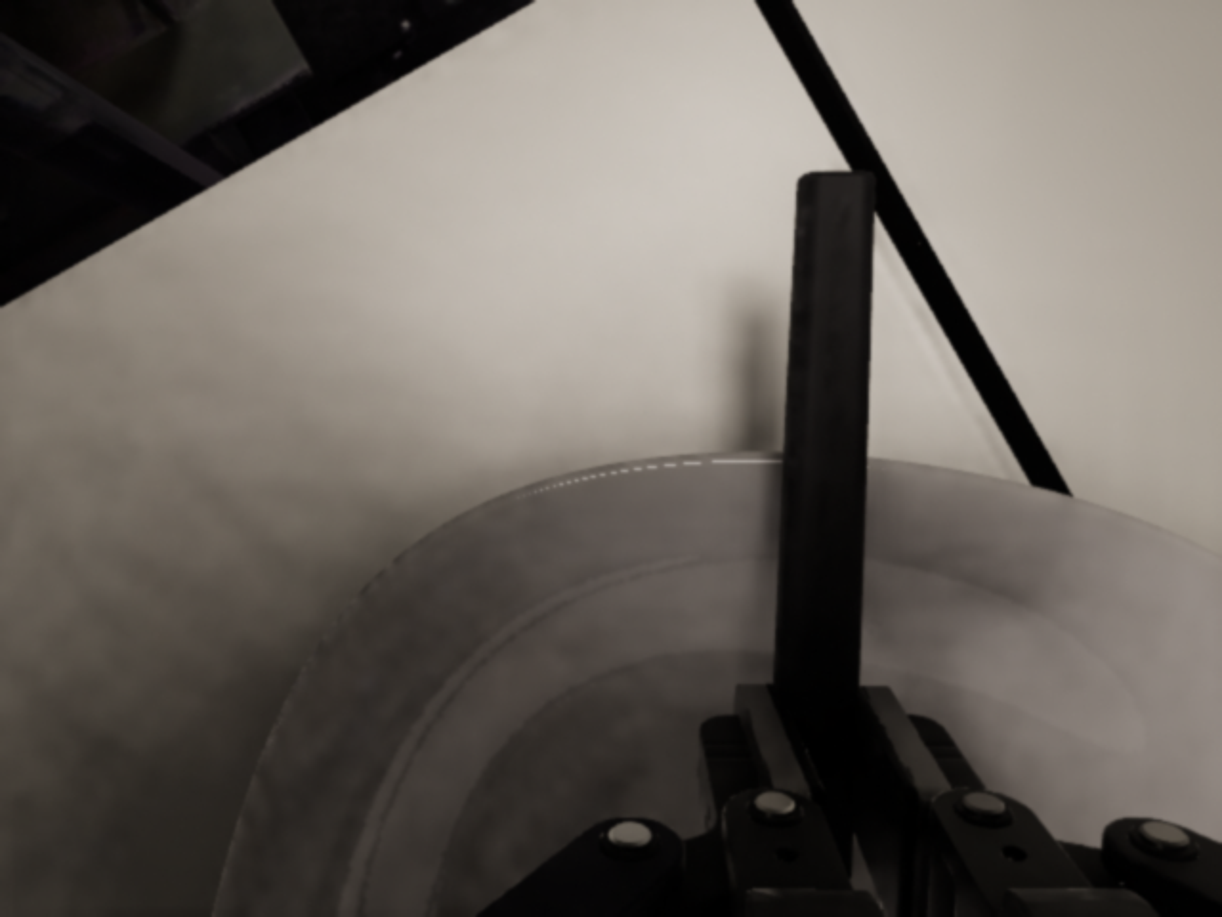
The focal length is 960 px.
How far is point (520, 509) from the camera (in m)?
0.16
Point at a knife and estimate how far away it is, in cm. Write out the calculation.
Location: (825, 543)
Opposite edges: (780, 521), (864, 524)
Size in pixels = √((864 - 780)² + (524 - 521)²) = 84 px
Physical size ≈ 1.3 cm
Distance = focal length × physical size / size in pixels = 960 × 1.3 / 84 = 14.9 cm
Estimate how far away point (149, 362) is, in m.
0.20
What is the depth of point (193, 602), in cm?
20.1
